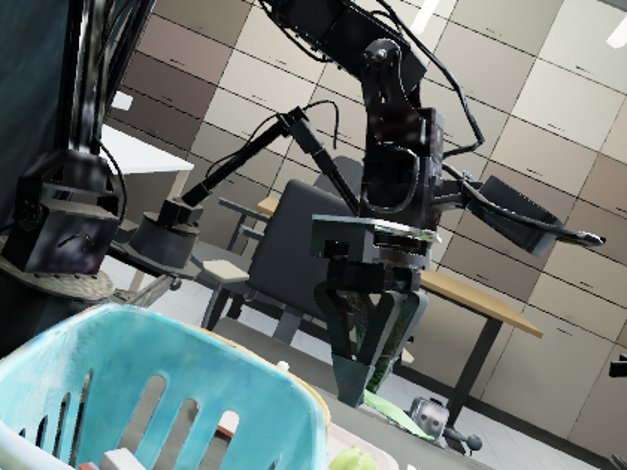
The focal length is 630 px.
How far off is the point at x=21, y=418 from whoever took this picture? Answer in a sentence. The camera is separated from the point at x=21, y=418 by 35.2 cm.
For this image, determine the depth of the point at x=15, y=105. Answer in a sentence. The camera is separated from the point at x=15, y=105 by 77.0 cm.
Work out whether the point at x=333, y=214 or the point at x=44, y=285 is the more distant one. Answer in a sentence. Of the point at x=333, y=214 and the point at x=44, y=285, the more distant from the viewpoint is the point at x=333, y=214.
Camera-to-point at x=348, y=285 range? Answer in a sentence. From the lens, the point at x=348, y=285 is about 40.4 cm away.
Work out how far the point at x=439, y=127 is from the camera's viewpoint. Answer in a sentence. The range from the camera to the point at x=439, y=127 is 43.0 cm.
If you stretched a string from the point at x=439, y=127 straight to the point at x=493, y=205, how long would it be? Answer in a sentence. As the crow flies, the point at x=439, y=127 to the point at x=493, y=205 is 8.0 cm.
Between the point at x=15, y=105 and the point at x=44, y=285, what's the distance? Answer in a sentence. The estimated distance from the point at x=44, y=285 to the point at x=15, y=105 is 36.6 cm.
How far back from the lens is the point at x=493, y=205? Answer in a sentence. The z-distance from the camera to the point at x=493, y=205 is 37.5 cm.
